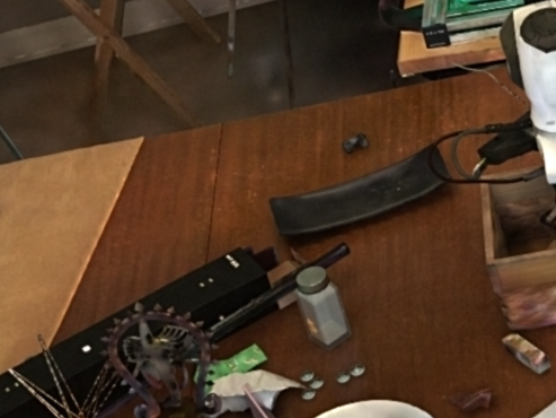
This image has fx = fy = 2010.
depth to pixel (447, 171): 284 centimeters
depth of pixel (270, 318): 273 centimeters
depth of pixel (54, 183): 315 centimeters
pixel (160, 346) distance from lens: 248 centimeters
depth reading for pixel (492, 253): 252 centimeters
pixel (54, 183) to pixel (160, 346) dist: 73 centimeters
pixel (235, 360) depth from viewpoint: 266 centimeters
